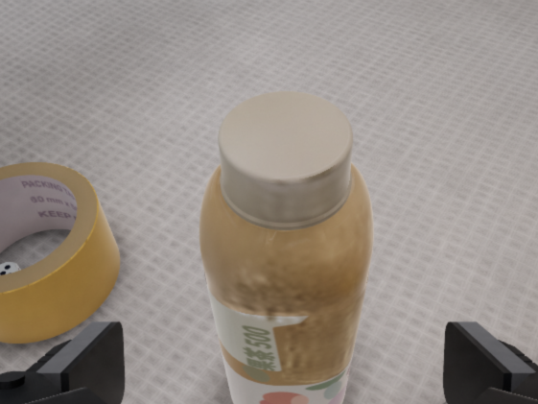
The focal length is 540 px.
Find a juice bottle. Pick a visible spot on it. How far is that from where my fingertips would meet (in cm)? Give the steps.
Where the fingertips would meet: pixel (283, 349), depth ≈ 15.1 cm
Juice bottle: pixel (269, 300), depth ≈ 17.6 cm
Forward = object depth - fingertip depth = 17.6 - 15.1 = 2.5 cm
Right of the fingertips ≈ -0.4 cm
Down from the fingertips ≈ -1.0 cm
Total distance = √(forward² + right² + down²) = √(2.5² + (-0.4)² + (-1.0)²) = 2.7 cm
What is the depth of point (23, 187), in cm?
33.7
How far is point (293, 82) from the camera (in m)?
0.47
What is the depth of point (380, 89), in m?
0.46
